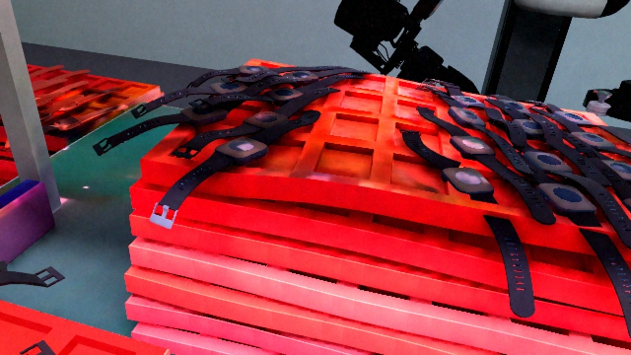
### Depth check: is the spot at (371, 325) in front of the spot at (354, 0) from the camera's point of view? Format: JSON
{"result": true}

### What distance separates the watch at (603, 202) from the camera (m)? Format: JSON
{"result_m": 0.396}

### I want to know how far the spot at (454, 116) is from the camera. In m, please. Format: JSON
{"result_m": 0.564}

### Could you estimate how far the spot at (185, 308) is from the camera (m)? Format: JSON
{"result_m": 0.482}

